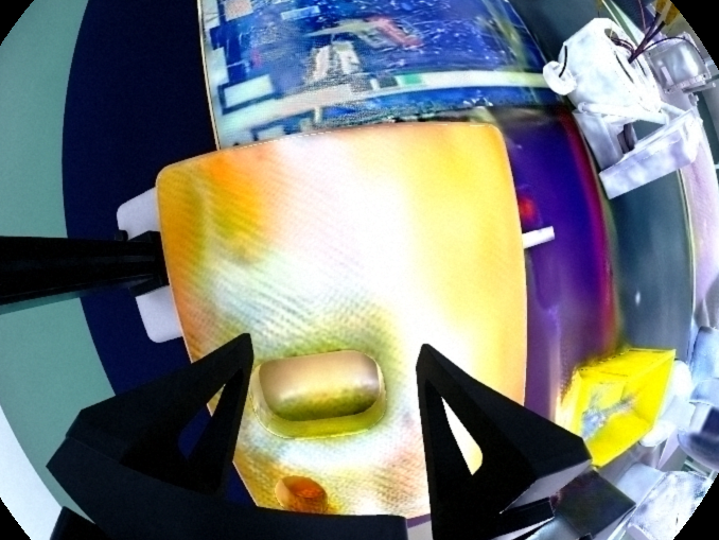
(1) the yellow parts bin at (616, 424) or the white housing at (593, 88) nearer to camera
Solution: the white housing
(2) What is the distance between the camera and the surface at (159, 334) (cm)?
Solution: around 72.0 cm
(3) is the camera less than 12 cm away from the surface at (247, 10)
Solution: no
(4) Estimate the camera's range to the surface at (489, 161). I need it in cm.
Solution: around 15.8 cm
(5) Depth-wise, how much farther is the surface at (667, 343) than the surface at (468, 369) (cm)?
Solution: around 13.6 cm
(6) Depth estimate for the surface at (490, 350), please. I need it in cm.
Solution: around 16.5 cm
